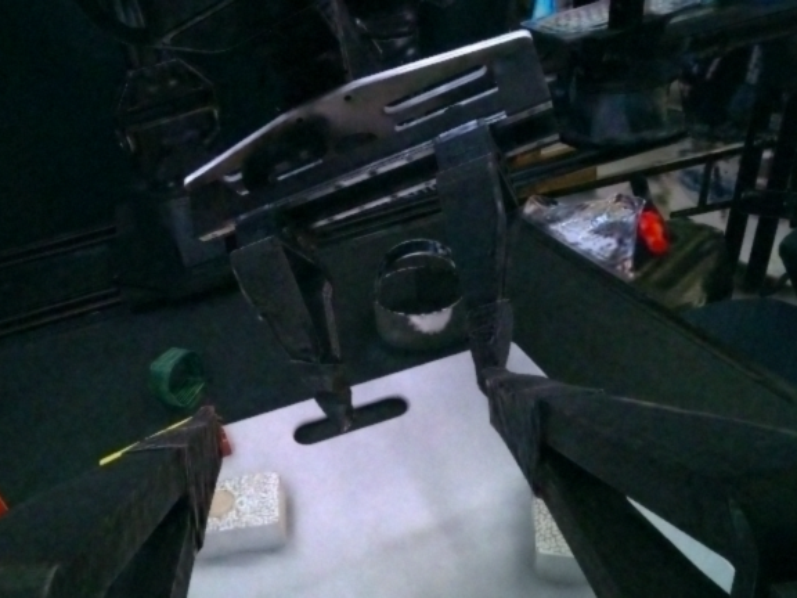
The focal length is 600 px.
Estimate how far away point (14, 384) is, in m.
0.527
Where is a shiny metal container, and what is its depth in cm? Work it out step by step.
Location: (419, 338)
Edges: (410, 241), (425, 350)
Apparent size = √((425 - 410)² + (350 - 241)²) = 110 px
True size ≈ 8.5 cm
Depth = focal length × true size / apparent size = 600 × 8.5 / 110 = 46.4 cm
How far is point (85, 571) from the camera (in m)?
0.079
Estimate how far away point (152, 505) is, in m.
0.104
